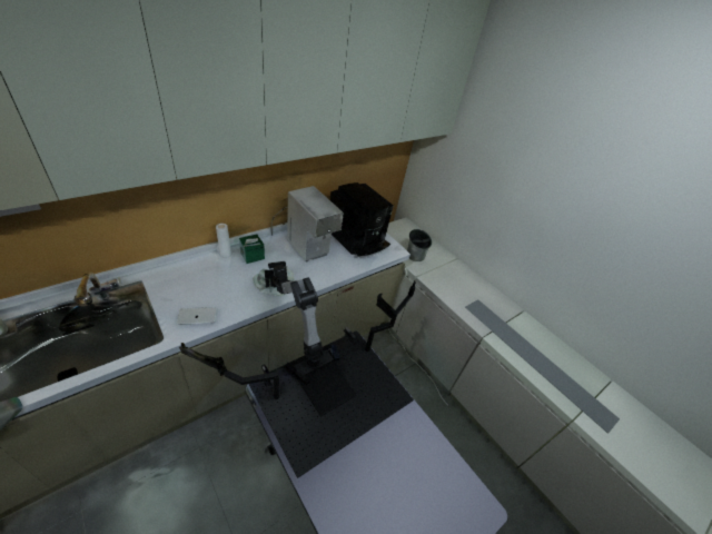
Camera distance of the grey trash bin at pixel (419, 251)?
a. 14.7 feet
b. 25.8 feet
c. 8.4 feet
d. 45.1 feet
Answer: c. 8.4 feet
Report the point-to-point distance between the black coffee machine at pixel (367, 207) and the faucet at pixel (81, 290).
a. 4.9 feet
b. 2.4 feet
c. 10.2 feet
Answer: a. 4.9 feet
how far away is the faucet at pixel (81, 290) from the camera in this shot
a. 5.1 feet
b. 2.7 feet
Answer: a. 5.1 feet
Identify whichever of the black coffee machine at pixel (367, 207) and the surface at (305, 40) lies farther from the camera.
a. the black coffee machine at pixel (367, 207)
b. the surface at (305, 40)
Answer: a. the black coffee machine at pixel (367, 207)
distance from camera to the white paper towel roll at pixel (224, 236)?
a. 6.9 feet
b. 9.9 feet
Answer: a. 6.9 feet
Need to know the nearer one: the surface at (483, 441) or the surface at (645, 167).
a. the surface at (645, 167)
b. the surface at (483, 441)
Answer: a. the surface at (645, 167)
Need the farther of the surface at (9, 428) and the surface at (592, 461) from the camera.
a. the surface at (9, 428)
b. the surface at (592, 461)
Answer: b. the surface at (592, 461)
